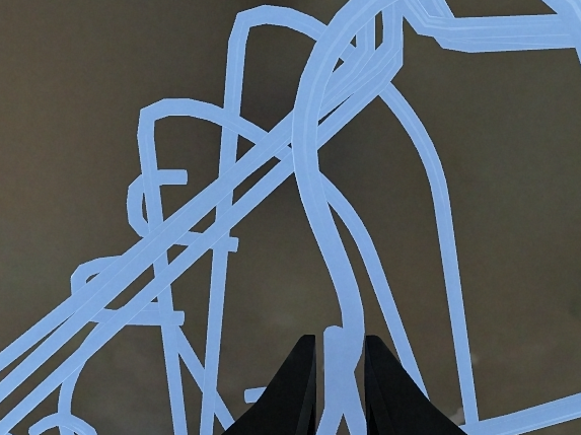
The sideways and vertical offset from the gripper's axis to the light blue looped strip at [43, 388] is 9.6 cm left and 4.2 cm down.
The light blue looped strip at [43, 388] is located 10.8 cm from the end effector's fingertips.
